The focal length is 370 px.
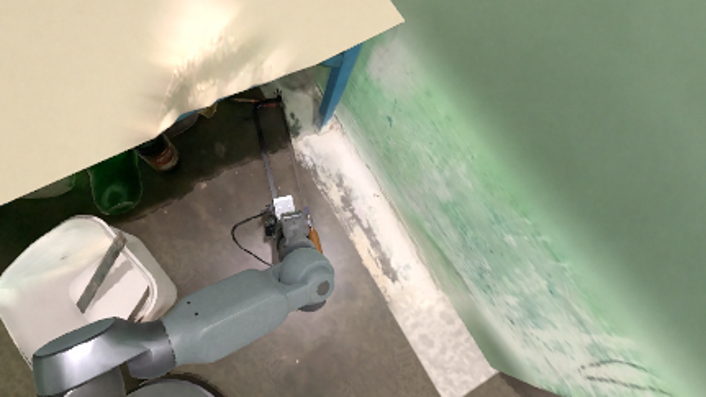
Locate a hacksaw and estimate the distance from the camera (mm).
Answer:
[257, 127], 943 mm

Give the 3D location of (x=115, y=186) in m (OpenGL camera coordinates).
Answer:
(-0.538, 0.024, -0.769)

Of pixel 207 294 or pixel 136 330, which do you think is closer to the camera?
pixel 136 330

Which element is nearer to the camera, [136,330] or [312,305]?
[136,330]

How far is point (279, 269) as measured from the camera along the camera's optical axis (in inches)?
25.79

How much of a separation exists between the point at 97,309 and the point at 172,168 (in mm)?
374

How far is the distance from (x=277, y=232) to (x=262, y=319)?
241 millimetres

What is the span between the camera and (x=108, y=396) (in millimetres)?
435

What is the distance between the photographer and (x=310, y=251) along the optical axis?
2.125 ft

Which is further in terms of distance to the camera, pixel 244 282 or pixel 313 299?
pixel 313 299

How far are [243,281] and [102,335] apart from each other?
0.208 meters

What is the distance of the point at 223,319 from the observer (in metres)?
0.514

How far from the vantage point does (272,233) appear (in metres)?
0.785

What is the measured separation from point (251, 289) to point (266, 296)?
0.027 m

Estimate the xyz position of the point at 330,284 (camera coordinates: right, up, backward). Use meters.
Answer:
(-0.043, -0.147, -0.638)

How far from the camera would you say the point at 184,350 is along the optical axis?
19.42 inches

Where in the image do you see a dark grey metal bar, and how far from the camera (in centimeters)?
[118, 243], 61.5 centimeters

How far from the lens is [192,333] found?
0.494m

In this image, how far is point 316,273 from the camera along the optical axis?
62.0 centimetres
